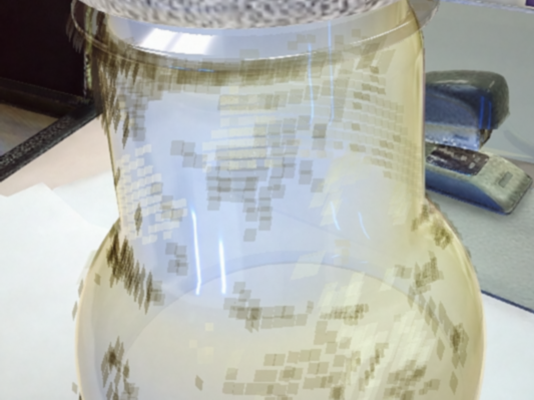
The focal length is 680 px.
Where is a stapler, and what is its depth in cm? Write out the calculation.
Location: (452, 147)
Endpoints: (478, 70), (478, 207)
Apparent size = 207 − 70 = 137 px
Actual size ≈ 6.5 cm
Distance from the camera = focal length × actual size ÷ apparent size = 680 × 6.5 ÷ 137 = 32.3 cm
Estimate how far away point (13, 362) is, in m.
0.258
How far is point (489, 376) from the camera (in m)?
0.248
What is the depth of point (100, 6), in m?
0.063
